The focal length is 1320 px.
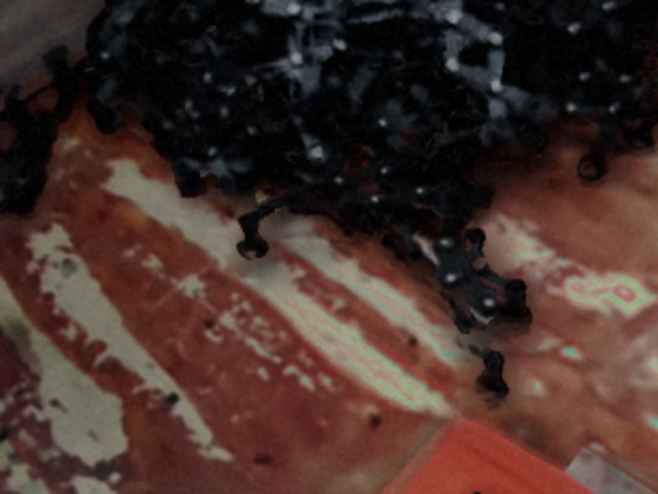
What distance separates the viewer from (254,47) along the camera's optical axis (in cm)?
64.0

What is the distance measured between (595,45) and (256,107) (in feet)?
0.571

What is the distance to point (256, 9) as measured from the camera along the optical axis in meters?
0.639

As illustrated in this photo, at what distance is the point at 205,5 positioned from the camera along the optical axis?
676 millimetres

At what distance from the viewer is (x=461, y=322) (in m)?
0.586

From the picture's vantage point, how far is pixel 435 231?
636 mm

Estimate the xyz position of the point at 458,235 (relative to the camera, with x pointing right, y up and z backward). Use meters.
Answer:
(0.062, 0.006, -0.627)

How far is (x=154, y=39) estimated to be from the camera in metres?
0.673

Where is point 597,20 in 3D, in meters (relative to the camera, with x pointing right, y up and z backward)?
(0.134, 0.113, -0.659)

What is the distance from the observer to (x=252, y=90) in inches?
25.16

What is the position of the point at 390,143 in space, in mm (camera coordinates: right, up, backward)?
(31, 52, -666)

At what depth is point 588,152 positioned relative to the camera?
66.7 centimetres

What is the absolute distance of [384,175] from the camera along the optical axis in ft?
2.126
